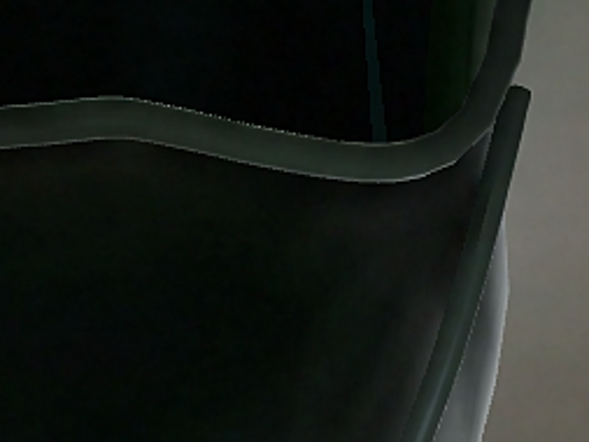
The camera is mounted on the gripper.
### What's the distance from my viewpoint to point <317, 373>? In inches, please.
5.4

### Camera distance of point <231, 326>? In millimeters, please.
129

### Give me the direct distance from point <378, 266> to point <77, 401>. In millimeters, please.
26

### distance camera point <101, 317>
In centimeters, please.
12.6

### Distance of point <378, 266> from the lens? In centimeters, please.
13.4

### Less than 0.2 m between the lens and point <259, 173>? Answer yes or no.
Yes

